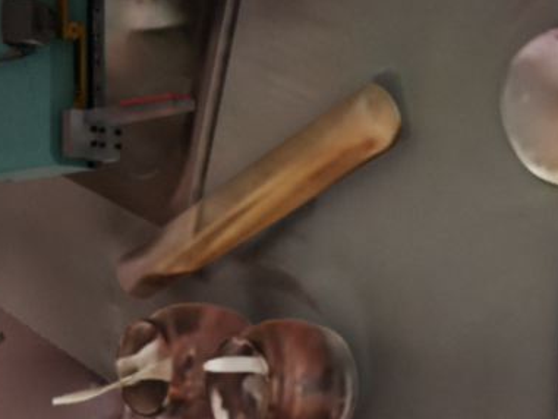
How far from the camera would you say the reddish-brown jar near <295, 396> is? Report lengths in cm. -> 95.3 cm.
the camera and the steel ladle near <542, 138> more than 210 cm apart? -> No.
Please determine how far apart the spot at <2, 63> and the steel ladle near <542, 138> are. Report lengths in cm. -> 31.0 cm.
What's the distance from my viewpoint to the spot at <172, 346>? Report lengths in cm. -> 102.0 cm.
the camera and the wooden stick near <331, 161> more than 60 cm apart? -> Yes.
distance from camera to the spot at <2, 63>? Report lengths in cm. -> 89.2 cm.
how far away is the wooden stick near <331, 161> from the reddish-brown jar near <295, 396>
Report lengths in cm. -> 14.8 cm.
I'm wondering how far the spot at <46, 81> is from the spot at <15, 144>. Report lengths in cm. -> 4.1 cm.
